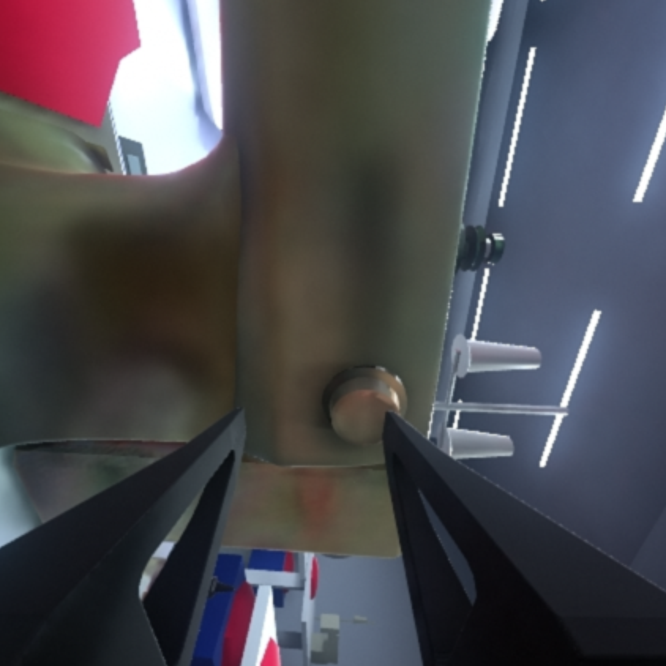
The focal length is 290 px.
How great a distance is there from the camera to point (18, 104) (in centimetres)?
15.4

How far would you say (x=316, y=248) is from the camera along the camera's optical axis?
112mm

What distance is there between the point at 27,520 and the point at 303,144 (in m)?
0.265

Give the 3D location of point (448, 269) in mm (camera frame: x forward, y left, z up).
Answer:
(119, -48, 27)

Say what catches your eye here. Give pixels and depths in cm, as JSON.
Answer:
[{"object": "sewing machine stitch dial", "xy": [366, 398], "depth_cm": 12.2}]

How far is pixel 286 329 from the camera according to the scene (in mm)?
123

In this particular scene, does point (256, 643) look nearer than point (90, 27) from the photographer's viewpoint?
No

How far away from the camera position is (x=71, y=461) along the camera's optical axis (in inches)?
6.22

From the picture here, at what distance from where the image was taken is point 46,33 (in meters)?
0.163

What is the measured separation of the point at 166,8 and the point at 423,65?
368 mm

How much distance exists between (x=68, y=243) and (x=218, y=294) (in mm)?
64

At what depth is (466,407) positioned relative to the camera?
1.846 feet

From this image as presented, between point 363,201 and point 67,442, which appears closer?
point 363,201

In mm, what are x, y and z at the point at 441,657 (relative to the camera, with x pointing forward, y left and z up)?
(72, -25, -76)

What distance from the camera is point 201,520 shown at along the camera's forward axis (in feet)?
0.283

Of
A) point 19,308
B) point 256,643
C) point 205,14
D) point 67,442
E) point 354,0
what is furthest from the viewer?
point 256,643

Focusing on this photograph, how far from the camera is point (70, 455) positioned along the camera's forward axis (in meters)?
0.158

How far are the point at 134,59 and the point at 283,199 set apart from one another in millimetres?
282
